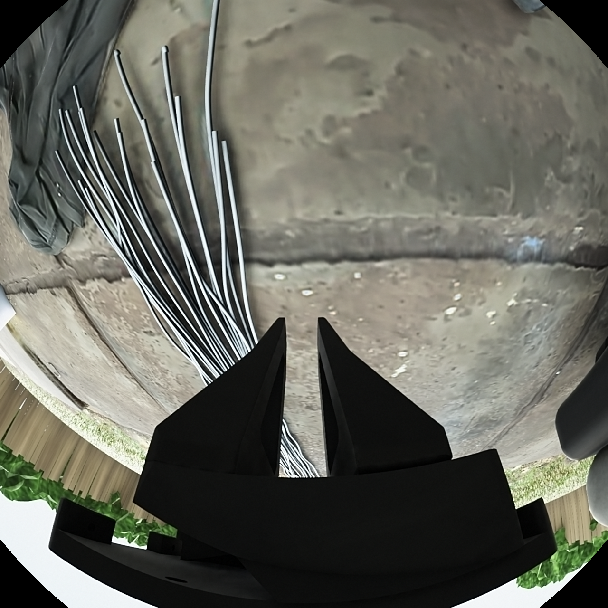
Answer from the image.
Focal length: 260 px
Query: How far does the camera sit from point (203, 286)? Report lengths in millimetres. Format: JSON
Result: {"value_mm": 187}
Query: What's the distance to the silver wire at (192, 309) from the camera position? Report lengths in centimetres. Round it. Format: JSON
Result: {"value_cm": 21}
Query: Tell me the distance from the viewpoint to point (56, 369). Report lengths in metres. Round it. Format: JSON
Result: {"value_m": 0.52}
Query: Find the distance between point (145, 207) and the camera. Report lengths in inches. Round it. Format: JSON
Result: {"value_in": 6}
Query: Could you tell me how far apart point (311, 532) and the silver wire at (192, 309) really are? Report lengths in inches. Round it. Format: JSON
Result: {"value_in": 8}
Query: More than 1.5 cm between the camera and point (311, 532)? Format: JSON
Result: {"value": true}
